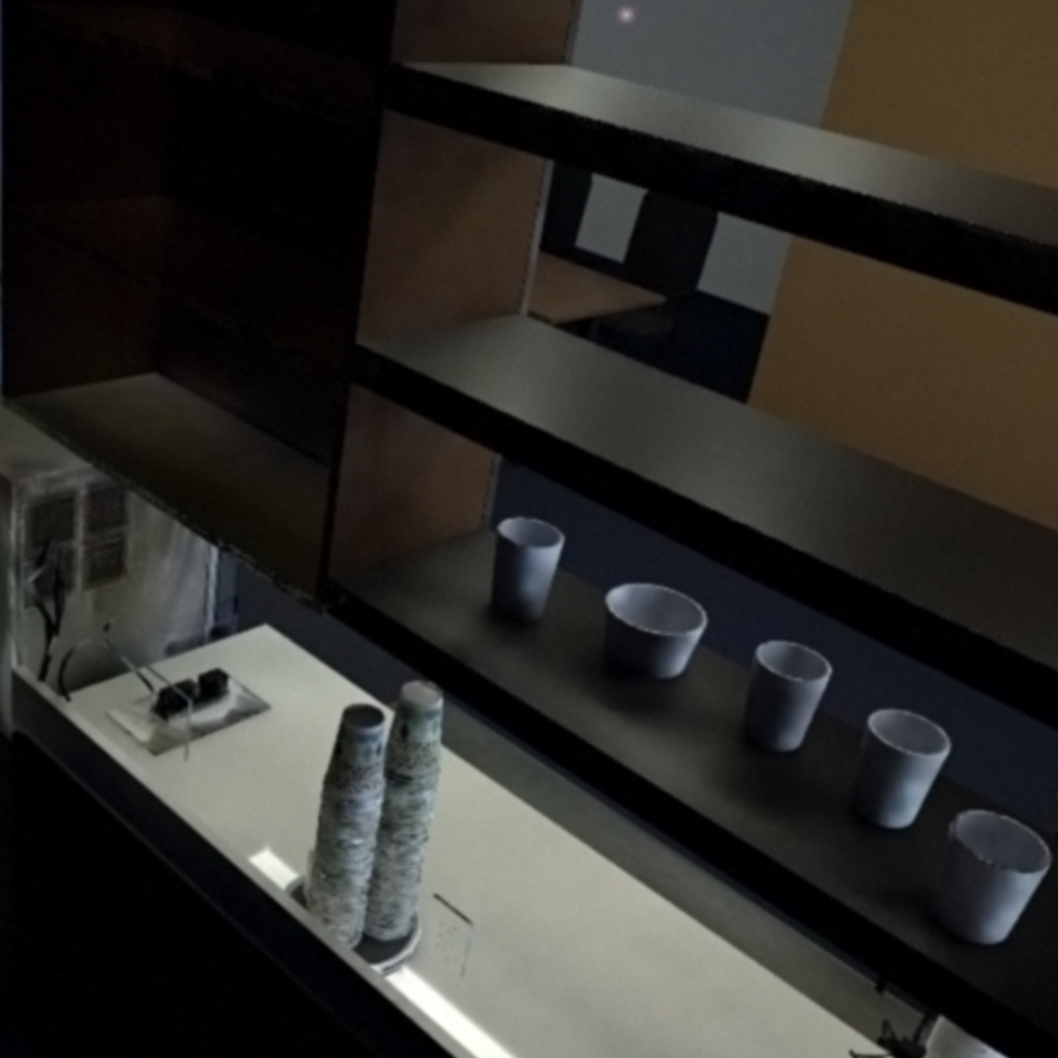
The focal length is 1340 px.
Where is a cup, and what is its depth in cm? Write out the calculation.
Location: (913, 760)
Edges: (885, 825), (913, 714)
Span in pixels = √((913 - 885)² + (825 - 714)²) = 114 px
Real span ≈ 12.2 cm
Distance from the camera = focal length × real span / span in pixels = 1340 × 12.2 / 114 = 143.4 cm
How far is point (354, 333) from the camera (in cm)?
158.6
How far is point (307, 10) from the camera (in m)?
1.940
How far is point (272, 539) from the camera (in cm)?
189.5
